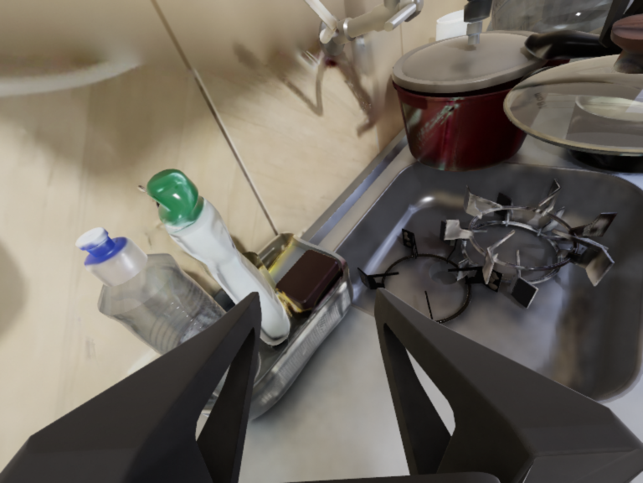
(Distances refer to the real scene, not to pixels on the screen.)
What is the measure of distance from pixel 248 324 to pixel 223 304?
32.8 cm

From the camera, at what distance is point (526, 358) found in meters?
0.377

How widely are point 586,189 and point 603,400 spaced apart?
367 millimetres

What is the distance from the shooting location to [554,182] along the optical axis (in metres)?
0.466

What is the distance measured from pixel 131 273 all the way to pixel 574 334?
0.529 metres

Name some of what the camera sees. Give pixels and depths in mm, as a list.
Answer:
- pressure cooker lid [501, 54]: 428 mm
- metal stove grate [598, 269]: 364 mm
- white bottle [238, 279]: 247 mm

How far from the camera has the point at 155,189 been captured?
19.3 cm

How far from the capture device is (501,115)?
1.371 feet

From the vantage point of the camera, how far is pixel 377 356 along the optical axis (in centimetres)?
33.0

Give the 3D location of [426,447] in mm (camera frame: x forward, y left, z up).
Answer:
(82, -32, -62)

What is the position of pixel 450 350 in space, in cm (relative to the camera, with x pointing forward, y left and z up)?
(6.3, -3.0, -2.5)

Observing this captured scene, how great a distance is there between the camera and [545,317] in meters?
0.406

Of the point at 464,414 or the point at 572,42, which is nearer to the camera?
the point at 464,414

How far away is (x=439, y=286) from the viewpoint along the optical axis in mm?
498

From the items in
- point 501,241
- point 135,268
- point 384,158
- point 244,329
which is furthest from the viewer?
point 384,158

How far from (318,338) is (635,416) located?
299mm

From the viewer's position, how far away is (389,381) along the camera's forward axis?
0.101m

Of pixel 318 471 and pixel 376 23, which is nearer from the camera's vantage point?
pixel 318 471
